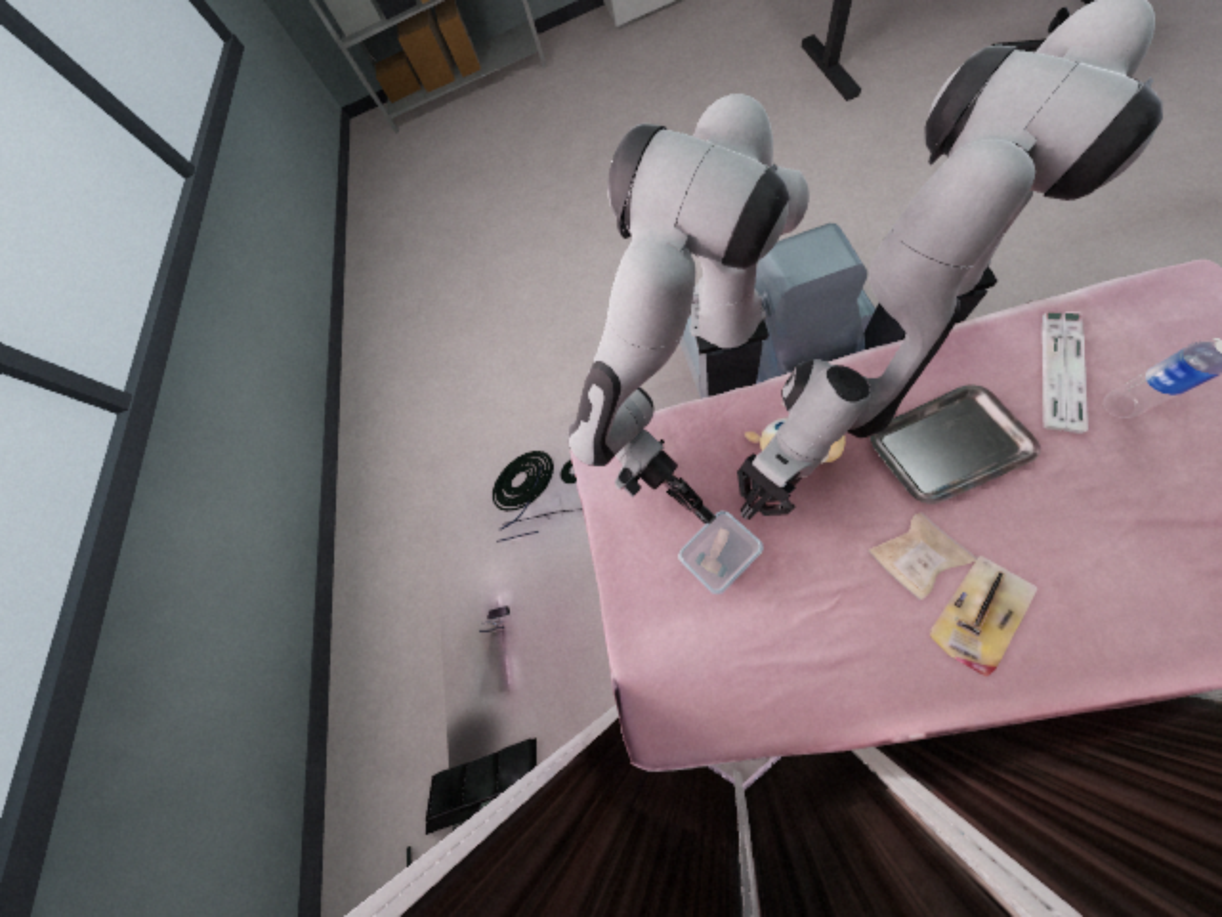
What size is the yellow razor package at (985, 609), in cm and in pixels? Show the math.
Real span ≈ 19.0 cm
Opposite edges: (956, 660), (1008, 571)
Span in the image = √((1008 − 956)² + (660 − 571)²) = 103 px
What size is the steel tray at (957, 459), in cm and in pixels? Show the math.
Real span ≈ 25.7 cm
Opposite edges: (893, 472), (1013, 415)
Span in the image = √((1013 − 893)² + (472 − 415)²) = 133 px
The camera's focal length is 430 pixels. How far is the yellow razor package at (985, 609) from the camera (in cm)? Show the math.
Depth = focal length × real span ÷ span in the image = 430 × 19.0 ÷ 103 = 79.3 cm
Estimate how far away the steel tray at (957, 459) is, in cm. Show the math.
Depth = focal length × real span ÷ span in the image = 430 × 25.7 ÷ 133 = 83.1 cm
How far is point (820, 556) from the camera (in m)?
0.85
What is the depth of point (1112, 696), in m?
0.68
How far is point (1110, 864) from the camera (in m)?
0.48
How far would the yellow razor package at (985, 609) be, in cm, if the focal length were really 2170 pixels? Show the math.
Depth = focal length × real span ÷ span in the image = 2170 × 19.0 ÷ 103 = 400.3 cm
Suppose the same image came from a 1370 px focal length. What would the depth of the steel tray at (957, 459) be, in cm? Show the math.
Depth = focal length × real span ÷ span in the image = 1370 × 25.7 ÷ 133 = 264.7 cm
